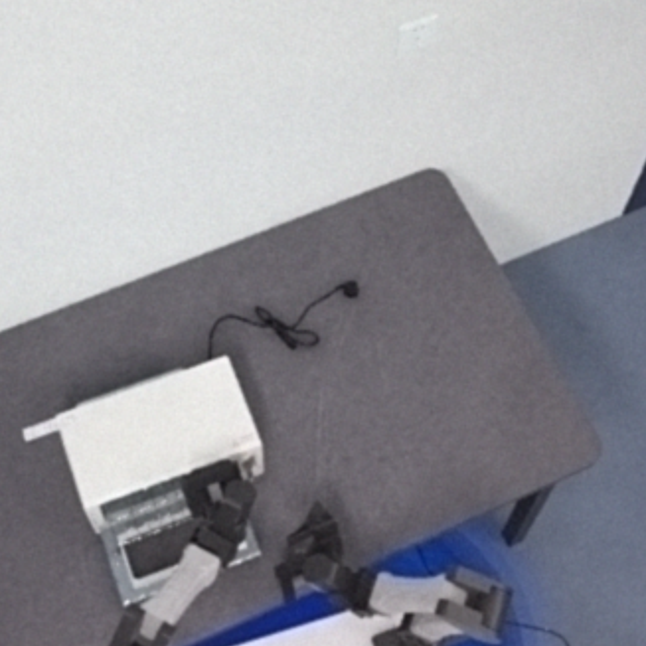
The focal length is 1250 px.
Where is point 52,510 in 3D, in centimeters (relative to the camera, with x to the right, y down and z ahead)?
(-55.7, 38.5, 259.0)

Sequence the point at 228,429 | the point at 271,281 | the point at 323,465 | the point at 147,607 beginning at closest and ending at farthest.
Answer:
the point at 147,607 → the point at 228,429 → the point at 323,465 → the point at 271,281

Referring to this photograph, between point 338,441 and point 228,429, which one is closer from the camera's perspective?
point 228,429

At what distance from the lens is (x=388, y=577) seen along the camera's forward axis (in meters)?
2.26

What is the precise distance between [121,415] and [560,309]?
1626mm

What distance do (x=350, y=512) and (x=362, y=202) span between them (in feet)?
2.44

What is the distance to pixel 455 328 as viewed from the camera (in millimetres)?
2782

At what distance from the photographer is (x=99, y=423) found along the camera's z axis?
8.065 ft

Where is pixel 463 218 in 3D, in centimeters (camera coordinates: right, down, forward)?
(32.6, -24.4, 290.3)

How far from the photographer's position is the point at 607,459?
3461 mm

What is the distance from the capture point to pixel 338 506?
2605 mm

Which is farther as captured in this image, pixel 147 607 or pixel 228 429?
pixel 228 429

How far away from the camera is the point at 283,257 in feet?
9.35

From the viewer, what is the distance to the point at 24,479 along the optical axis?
2.62 meters

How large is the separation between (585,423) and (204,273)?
903mm

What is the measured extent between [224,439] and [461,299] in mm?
681

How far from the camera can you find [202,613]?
2.51 metres

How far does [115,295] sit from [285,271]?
38.5 cm

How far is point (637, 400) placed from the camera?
3.54m

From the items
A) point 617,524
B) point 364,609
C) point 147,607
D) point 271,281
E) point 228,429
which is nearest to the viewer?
point 147,607

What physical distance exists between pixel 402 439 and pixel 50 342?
2.617 ft

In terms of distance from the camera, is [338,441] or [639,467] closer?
[338,441]

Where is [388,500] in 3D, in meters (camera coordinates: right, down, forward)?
(0.135, 0.367, 2.612)
